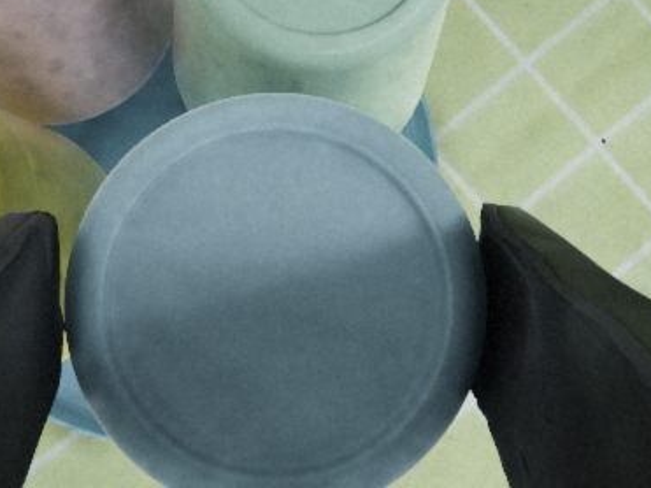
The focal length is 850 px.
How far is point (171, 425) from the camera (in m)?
0.109
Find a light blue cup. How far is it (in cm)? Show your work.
Pixel: (258, 322)
Edge pixels: (64, 290), (485, 290)
Apparent span = 485 - 64 = 421 px
Actual span ≈ 5.5 cm
Depth = focal length * actual span / apparent span = 850 * 5.5 / 421 = 11.1 cm
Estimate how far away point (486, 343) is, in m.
0.113
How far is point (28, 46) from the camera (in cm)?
19.5
